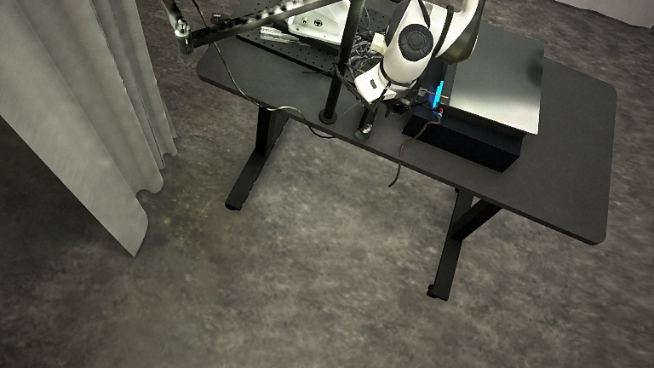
From this vantage point, how far off is the silver-topped slab near 478,83? 126 centimetres
depth from camera for the black box near 479,141 123 centimetres
Depth reading at the point at 43,326? 169 centimetres
